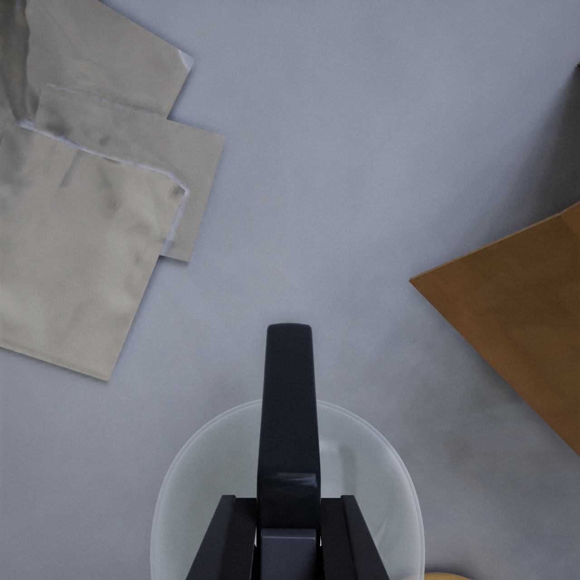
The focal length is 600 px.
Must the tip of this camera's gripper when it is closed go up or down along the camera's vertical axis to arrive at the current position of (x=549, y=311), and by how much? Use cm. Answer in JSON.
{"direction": "up", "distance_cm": 7.1}

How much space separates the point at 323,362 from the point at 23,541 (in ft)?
0.661

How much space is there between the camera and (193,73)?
257 millimetres

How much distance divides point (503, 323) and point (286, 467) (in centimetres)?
10.8

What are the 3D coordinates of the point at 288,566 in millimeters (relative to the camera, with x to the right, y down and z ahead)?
(0, 79, 173)

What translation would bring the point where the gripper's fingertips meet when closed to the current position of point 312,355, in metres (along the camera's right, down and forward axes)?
(0.009, -0.054, 0.032)

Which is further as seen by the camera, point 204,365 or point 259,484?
point 204,365

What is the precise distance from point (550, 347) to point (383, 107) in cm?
12.1

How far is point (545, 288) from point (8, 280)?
0.770 ft

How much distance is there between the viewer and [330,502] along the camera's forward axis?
19.4 cm

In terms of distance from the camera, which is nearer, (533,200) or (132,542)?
(533,200)

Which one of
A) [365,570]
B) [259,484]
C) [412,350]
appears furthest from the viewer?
[412,350]

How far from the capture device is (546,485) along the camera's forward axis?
0.324 meters

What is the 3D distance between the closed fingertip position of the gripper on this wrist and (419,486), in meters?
0.148

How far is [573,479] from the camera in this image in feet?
1.058

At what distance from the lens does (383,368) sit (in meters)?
0.302

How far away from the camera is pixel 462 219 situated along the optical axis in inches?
10.90

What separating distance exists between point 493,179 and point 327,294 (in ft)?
0.301

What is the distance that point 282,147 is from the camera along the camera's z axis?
10.51 inches

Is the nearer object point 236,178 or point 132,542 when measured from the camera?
point 236,178

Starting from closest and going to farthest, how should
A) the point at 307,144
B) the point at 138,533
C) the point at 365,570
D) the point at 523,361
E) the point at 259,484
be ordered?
1. the point at 365,570
2. the point at 259,484
3. the point at 523,361
4. the point at 307,144
5. the point at 138,533

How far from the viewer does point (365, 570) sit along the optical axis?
0.155m

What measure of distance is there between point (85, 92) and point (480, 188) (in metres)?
0.178

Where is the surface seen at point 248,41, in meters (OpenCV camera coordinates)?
(-0.018, -0.104, 0.253)

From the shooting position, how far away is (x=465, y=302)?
237 millimetres

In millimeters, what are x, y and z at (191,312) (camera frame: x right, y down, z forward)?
(-48, 11, 293)

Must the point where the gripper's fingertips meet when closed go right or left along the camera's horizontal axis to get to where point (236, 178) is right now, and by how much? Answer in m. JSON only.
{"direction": "left", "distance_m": 0.024}
